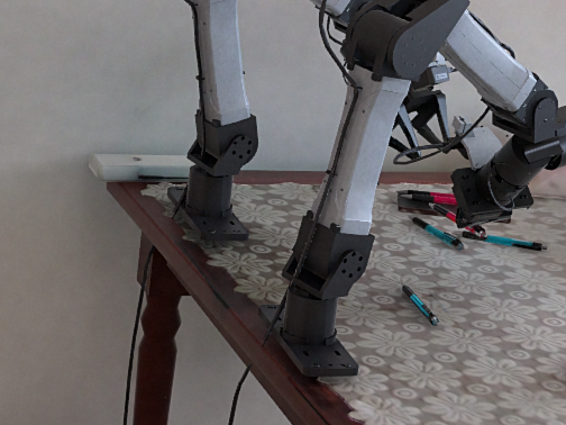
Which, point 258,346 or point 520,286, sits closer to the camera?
point 258,346

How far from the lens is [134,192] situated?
3061 millimetres

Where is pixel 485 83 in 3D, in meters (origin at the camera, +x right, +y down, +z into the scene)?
(0.247, -0.157, 2.548)

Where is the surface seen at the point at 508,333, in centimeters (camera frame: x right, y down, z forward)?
(28.9, 15.5, 268.5)

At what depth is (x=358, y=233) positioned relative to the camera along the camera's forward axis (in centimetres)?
249.1

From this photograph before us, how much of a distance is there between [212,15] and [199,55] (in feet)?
0.220

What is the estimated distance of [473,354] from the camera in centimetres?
260.0

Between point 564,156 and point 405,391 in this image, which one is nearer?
point 405,391

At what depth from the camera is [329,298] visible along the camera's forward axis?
2483 mm

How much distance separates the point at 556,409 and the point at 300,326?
0.319 m

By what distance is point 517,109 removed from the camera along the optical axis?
2.581 metres

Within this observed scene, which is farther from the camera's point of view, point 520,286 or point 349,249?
point 520,286

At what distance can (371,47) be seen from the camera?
2443mm

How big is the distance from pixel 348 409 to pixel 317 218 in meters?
0.239

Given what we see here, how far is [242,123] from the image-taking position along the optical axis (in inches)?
113.85

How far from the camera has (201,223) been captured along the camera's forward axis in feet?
9.486

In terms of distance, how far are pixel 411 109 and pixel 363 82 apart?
545 millimetres

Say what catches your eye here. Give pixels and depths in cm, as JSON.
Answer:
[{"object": "white rounded box", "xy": [140, 166], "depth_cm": 310.0}]
